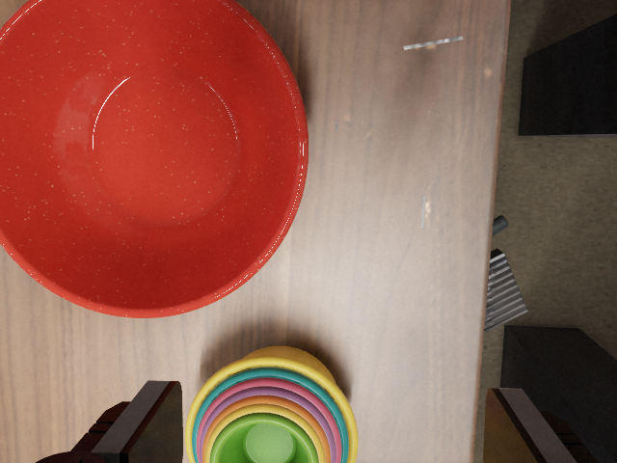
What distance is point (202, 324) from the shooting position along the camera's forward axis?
373 millimetres

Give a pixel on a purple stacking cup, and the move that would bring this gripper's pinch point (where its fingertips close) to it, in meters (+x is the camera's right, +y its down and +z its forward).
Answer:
(291,395), offset (-0.013, 0.033, 0.159)

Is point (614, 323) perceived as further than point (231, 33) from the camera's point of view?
Yes

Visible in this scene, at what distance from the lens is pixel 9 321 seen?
0.38m

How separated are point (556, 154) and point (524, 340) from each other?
34.5 cm

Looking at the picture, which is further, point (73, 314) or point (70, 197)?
point (73, 314)

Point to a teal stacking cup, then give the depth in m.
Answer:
(314, 385), 0.317 m

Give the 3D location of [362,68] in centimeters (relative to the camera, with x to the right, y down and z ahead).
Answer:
(2.8, -8.6, 34.7)

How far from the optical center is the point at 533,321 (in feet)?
4.14

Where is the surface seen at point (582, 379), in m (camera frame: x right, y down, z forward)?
(0.409, 0.221, 0.981)

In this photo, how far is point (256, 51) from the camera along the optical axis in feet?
1.01

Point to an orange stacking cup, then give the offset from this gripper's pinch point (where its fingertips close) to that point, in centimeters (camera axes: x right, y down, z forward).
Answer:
(265, 397), offset (-2.5, 3.3, 15.5)

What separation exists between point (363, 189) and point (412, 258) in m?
0.05

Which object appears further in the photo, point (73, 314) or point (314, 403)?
point (73, 314)

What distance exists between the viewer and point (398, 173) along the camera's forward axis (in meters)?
0.35

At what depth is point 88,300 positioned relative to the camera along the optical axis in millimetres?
318

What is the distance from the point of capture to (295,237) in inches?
14.26

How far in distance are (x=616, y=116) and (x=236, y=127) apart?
22.66 inches

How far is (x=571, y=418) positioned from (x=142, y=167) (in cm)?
73.7

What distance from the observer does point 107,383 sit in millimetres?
381

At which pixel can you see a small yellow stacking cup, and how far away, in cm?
[239,413], 30.1 cm
